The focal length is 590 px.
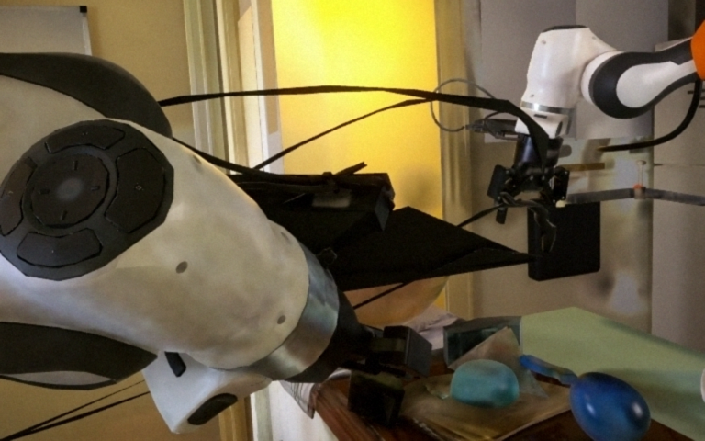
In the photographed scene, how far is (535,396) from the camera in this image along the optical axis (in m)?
0.602

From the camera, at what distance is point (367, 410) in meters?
0.591

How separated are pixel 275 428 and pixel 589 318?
0.777 metres

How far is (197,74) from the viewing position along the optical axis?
7.009ft

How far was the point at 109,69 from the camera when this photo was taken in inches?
12.94

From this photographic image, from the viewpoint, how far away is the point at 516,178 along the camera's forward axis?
1.027 metres

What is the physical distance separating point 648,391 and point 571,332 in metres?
0.313

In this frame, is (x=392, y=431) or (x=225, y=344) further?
(x=392, y=431)

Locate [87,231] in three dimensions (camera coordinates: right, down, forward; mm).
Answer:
(-96, 4, 215)

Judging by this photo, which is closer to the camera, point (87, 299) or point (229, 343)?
point (87, 299)

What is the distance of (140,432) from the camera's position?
7.254ft

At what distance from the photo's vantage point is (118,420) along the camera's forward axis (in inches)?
85.78

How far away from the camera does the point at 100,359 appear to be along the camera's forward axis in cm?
27.3

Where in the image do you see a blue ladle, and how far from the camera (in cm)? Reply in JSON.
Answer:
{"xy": [602, 399], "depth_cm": 50.1}

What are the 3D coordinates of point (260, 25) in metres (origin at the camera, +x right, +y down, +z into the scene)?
(-0.178, -0.376, 1.140)

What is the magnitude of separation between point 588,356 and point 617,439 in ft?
2.287

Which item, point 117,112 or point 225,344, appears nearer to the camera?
point 225,344

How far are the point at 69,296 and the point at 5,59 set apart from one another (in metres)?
0.169
